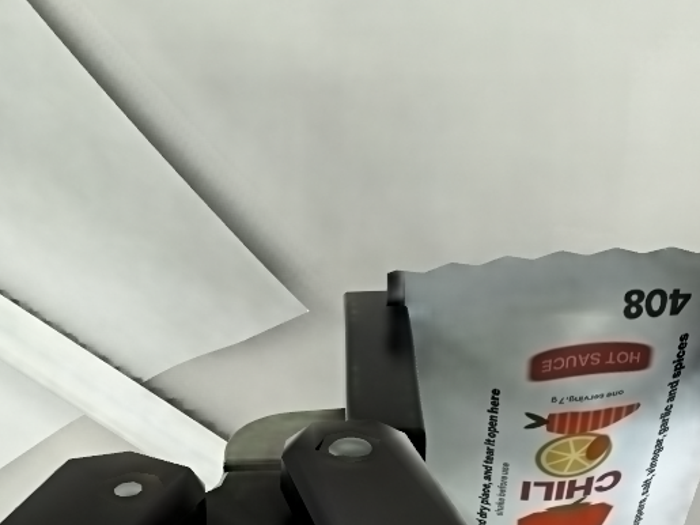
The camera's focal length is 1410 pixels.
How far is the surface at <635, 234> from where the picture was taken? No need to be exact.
0.24 meters, roughly.
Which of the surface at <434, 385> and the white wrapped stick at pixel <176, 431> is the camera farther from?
The white wrapped stick at pixel <176, 431> is the farther one.
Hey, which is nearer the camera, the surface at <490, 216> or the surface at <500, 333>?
The surface at <500, 333> is closer to the camera.
